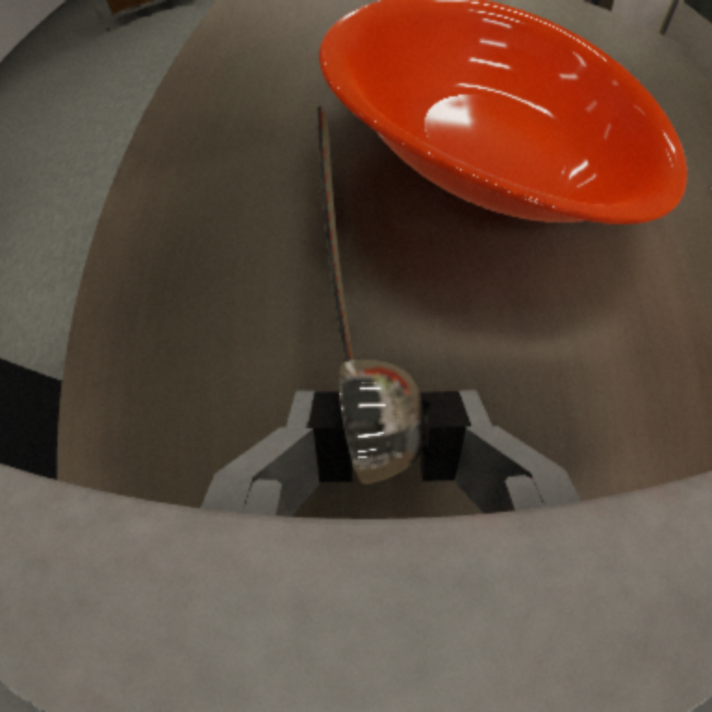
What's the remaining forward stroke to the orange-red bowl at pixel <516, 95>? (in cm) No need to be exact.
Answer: About 14cm
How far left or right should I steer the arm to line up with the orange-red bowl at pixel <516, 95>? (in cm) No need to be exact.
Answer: Right by 8cm
